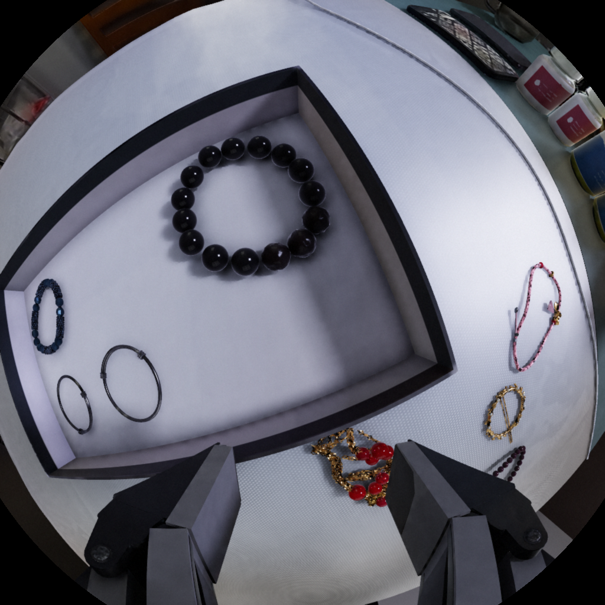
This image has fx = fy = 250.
Q: the depth at the spot at pixel 521,446?
A) 229 mm
B) 124 mm
A: B)
Q: Estimate the distance from the camera to the dark blue bead bracelet near 51,351.
A) 126 mm
B) 61 mm
A: A)
Q: Tell me how far into the scene the black large bead bracelet near 314,224 sits, measured from the camera.
A) 83 mm
B) 242 mm
C) 170 mm
D) 119 mm
A: D)
Q: From the camera, how far is the gold red jewellery near 363,453?
A) 266 mm
B) 122 mm
A: B)
Q: Depth to the gold round hair clip near 501,394, please.
A) 127 mm
B) 906 mm
C) 471 mm
D) 245 mm
A: A)
Q: In three-dimensional space, how far apart are the dark grey bangle near 142,355 and the dark blue bead bracelet near 51,351?
A) 155 mm
B) 108 mm
A: B)
Q: What is the depth value of the pink cord bracelet near 557,311?
A) 361 mm
B) 214 mm
C) 127 mm
D) 609 mm
A: C)
Q: The gold red jewellery near 363,453 from the black large bead bracelet near 314,224, distance?
A) 378 mm
B) 129 mm
C) 221 mm
A: B)
